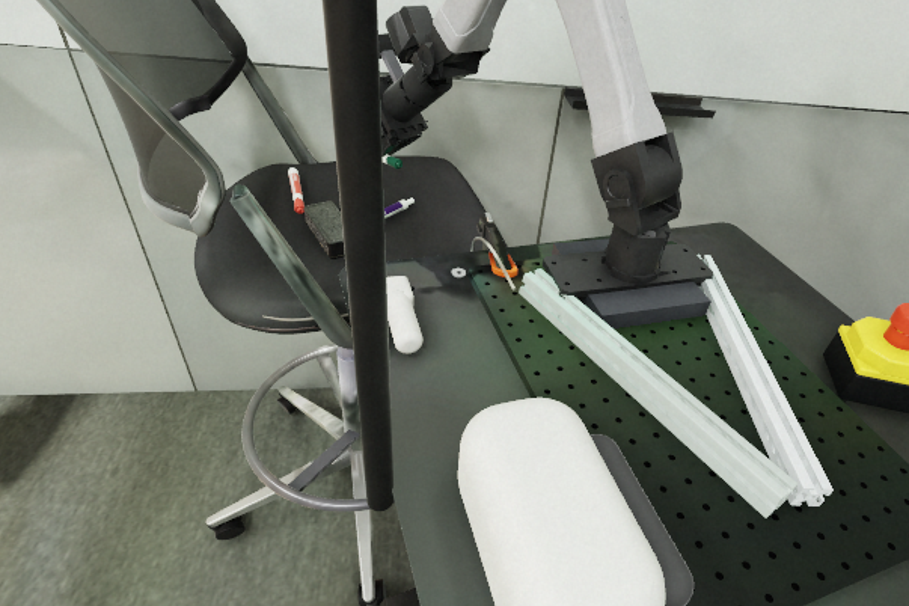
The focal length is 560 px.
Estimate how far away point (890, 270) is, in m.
1.645
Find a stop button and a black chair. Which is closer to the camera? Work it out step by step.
Stop button: at (899, 371), depth ~ 54.4 cm
Black chair: at (263, 264), depth ~ 83.9 cm
Comparison: 54.4 < 83.9
Closer: stop button
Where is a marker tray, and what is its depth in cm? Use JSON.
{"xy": [676, 107], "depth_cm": 113.5}
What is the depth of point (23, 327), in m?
1.354
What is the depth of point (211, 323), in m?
1.424
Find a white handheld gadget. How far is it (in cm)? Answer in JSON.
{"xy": [397, 302], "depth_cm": 57.7}
